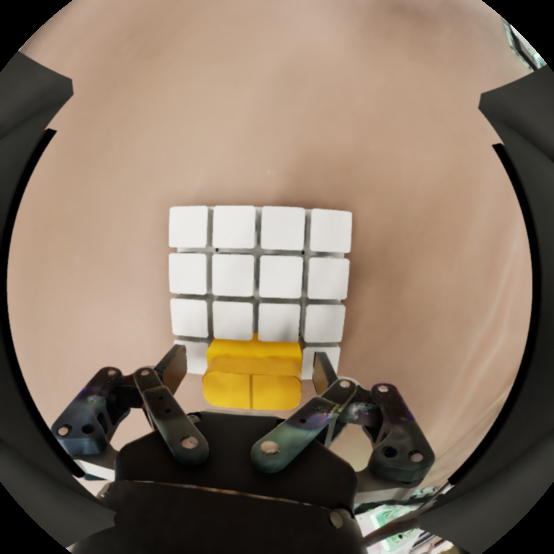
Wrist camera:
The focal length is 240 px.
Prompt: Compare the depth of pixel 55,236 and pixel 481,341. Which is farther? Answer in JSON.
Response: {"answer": "pixel 481,341"}

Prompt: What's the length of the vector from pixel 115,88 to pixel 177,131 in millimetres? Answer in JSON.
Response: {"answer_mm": 110}

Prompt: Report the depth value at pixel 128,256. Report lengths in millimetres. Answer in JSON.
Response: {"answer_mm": 176}

